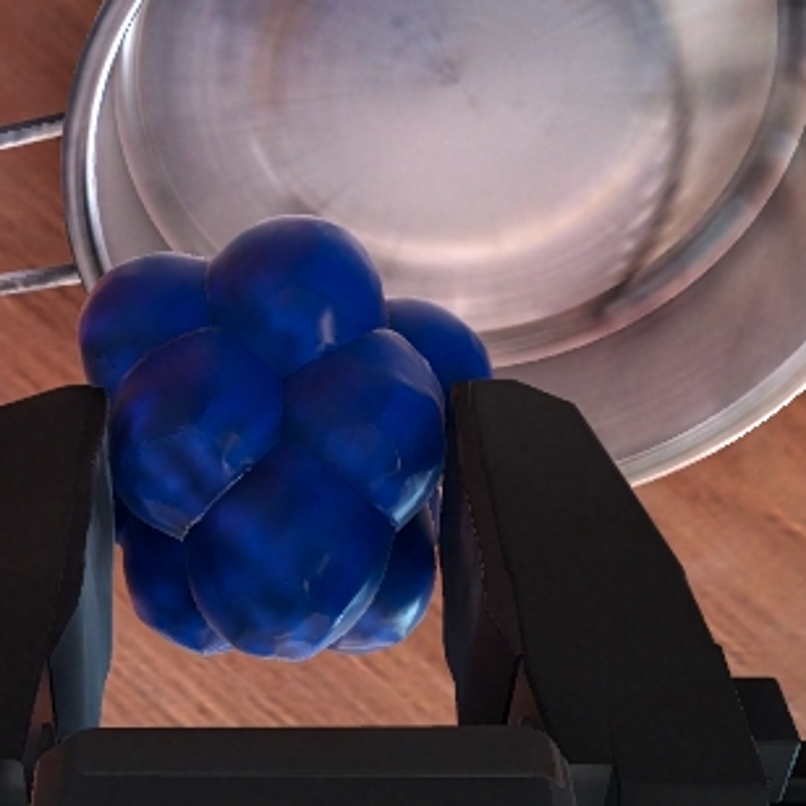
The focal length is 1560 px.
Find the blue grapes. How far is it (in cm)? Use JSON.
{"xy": [328, 414], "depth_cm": 14.3}
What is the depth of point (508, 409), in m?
0.145
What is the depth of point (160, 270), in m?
0.153
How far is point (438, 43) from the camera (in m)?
0.198
